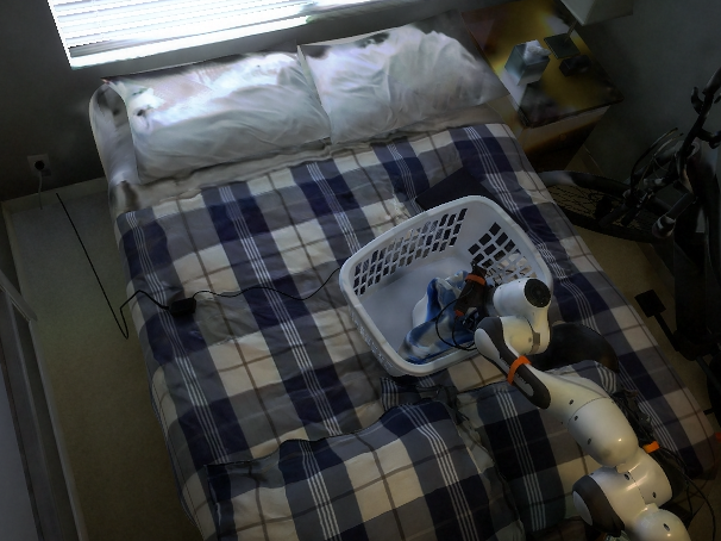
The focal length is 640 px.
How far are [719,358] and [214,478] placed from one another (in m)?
1.928

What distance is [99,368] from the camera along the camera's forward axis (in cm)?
245.6

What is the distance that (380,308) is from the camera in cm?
203.0

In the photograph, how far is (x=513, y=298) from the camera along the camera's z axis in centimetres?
147.8

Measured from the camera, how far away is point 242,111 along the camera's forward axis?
217.6 cm

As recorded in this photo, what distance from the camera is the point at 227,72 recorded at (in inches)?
89.00

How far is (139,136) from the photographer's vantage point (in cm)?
206.3

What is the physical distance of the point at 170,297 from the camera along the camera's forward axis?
75.28 inches

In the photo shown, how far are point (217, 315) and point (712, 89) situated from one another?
67.75 inches

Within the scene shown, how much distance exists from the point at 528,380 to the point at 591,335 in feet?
2.300

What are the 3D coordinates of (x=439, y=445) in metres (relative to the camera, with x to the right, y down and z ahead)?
(0.198, 0.435, 1.599)

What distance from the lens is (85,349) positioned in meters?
2.481

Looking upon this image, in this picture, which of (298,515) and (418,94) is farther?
(418,94)

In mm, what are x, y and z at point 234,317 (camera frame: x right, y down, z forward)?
(-372, 139, 1895)

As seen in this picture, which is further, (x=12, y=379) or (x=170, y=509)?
(x=170, y=509)

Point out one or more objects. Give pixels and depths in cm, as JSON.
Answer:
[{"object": "white pillow", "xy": [248, 93], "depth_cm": 222.6}, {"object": "bike", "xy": [698, 180], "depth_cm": 225.7}, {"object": "bedside lamp", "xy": [608, 4], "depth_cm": 237.7}, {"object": "tissue box", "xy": [522, 69], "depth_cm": 249.3}, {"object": "white laundry basket", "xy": [376, 322], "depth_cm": 200.5}]

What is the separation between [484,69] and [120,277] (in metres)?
1.687

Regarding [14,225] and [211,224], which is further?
[14,225]
